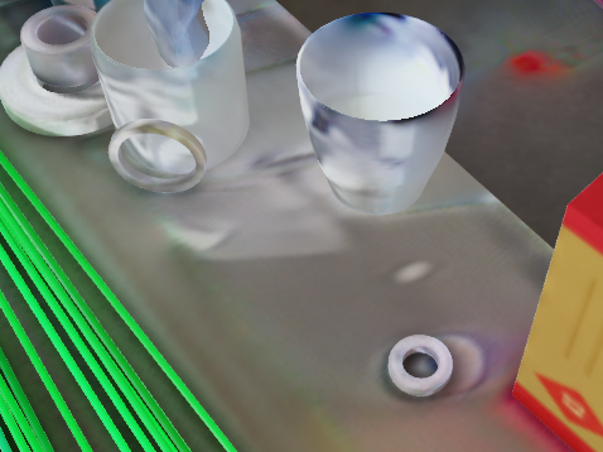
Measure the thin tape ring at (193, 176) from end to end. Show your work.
Real size ~ 5.9 cm
Opposite edges: (111, 140), (204, 171)
Size in pixels = sqrt((204 - 111)**2 + (171 - 140)**2) = 98 px
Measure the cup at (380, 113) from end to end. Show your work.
Real size ~ 12.5 cm
Opposite edges: (380, 12), (380, 214)
Size in pixels = 214 - 12 = 202 px
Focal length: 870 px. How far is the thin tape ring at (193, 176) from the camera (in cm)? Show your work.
Depth = focal length * real size / size in pixels = 870 * 5.9 / 98 = 52.4 cm
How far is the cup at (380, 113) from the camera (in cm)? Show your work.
Depth = focal length * real size / size in pixels = 870 * 12.5 / 202 = 53.8 cm
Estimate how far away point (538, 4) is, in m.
2.05
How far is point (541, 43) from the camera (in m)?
1.96
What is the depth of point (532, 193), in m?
1.67
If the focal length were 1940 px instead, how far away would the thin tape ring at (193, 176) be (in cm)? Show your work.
Depth = focal length * real size / size in pixels = 1940 * 5.9 / 98 = 116.8 cm
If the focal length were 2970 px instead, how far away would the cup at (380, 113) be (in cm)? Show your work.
Depth = focal length * real size / size in pixels = 2970 * 12.5 / 202 = 183.8 cm
